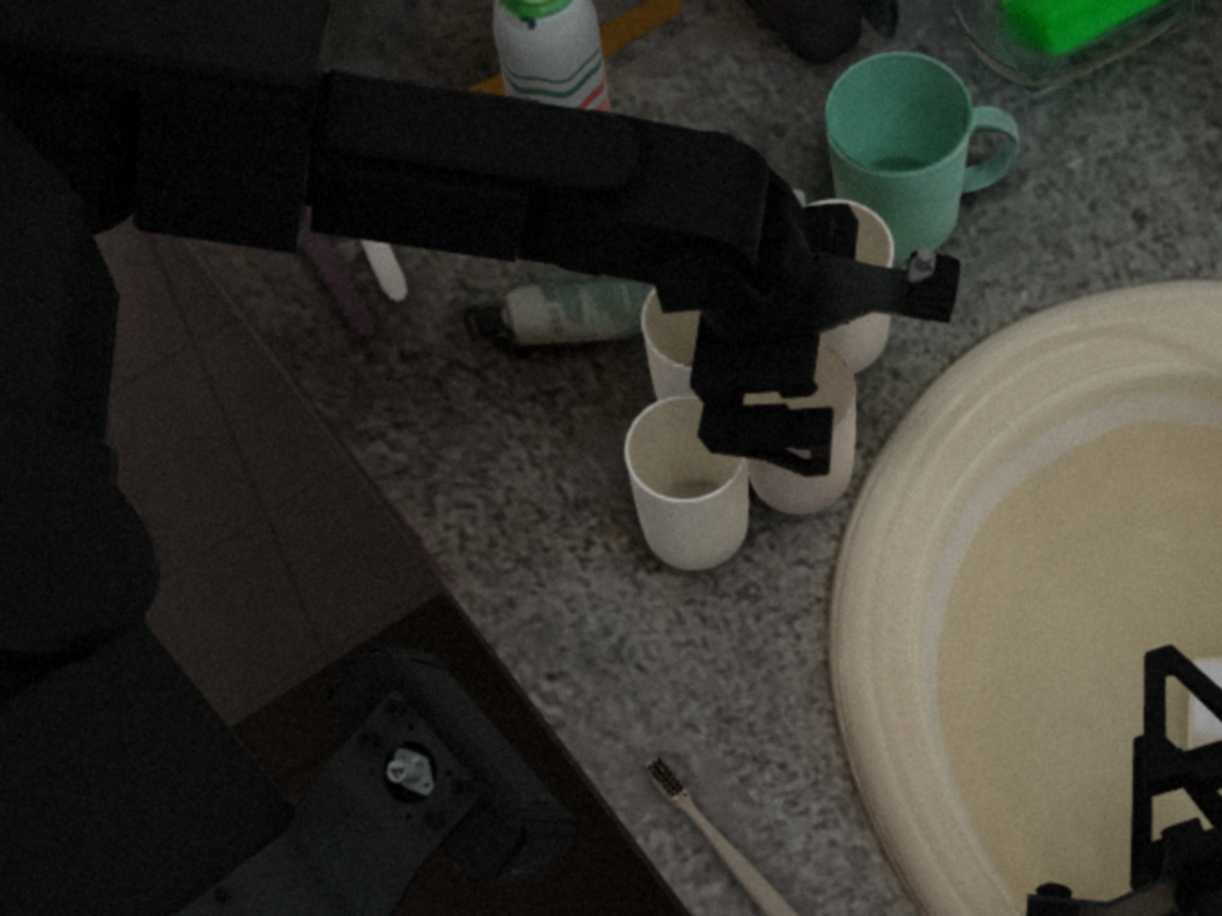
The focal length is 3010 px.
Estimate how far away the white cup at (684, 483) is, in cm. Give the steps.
Physical span ≈ 6.5 cm
Edges: (633, 496), (748, 467)
Span in pixels = √((748 - 633)² + (496 - 467)²) = 119 px
Depth = focal length × physical span / span in pixels = 3010 × 6.5 / 119 = 164.4 cm
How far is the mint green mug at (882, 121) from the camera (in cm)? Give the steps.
Physical span ≈ 9.8 cm
Edges: (836, 79), (961, 195)
Span in pixels = √((961 - 836)² + (195 - 79)²) = 171 px
Depth = focal length × physical span / span in pixels = 3010 × 9.8 / 171 = 172.5 cm
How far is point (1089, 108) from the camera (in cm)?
178.5
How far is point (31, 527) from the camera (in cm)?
112.0
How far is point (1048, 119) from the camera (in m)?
1.783
